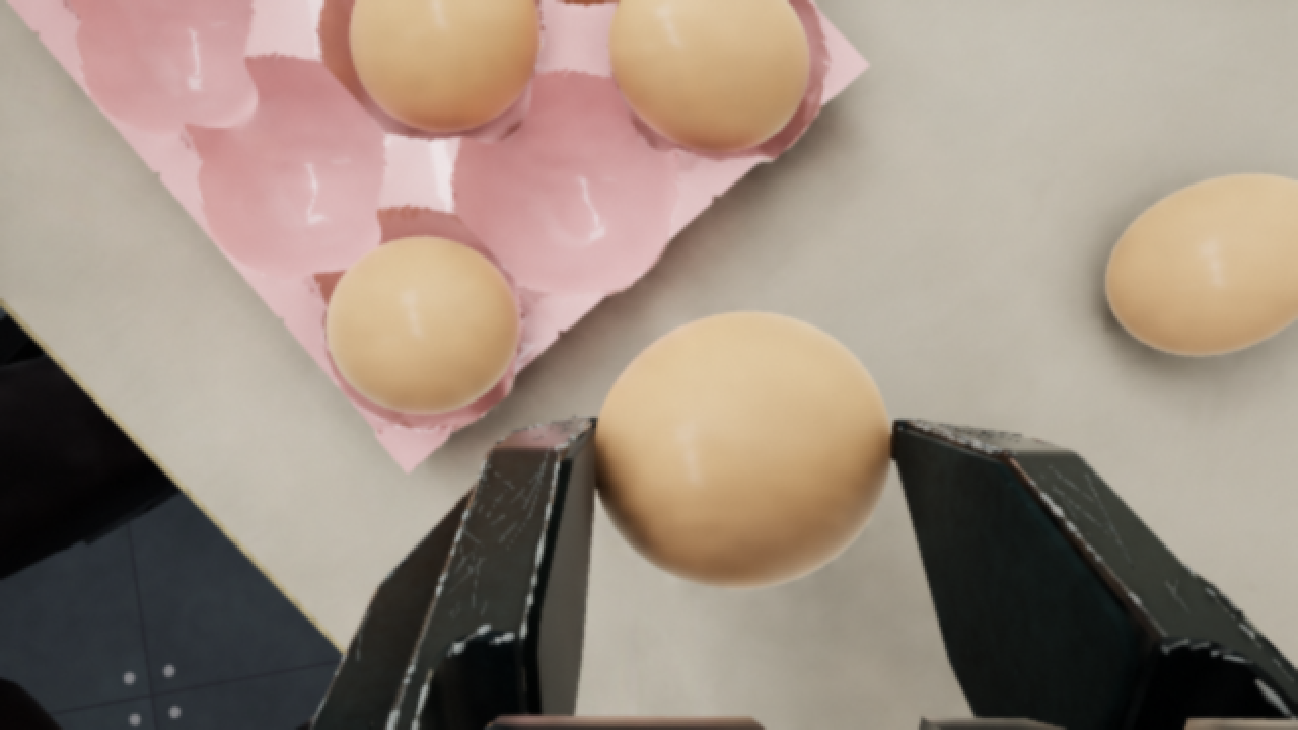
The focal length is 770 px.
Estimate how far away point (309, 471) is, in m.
0.202
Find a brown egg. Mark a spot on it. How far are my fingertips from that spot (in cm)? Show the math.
Where the fingertips would meet: pixel (745, 434), depth ≈ 10.7 cm
Brown egg: pixel (767, 447), depth ≈ 9.0 cm
Forward = object depth - fingertip depth = 9.0 - 10.7 = -1.7 cm
Right of the fingertips ≈ 0.0 cm
Down from the fingertips ≈ 0.0 cm
Distance = √(forward² + right² + down²) = √((-1.7)² + 0.0² + 0.0²) = 1.7 cm
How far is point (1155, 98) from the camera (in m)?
0.206
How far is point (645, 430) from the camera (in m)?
0.092
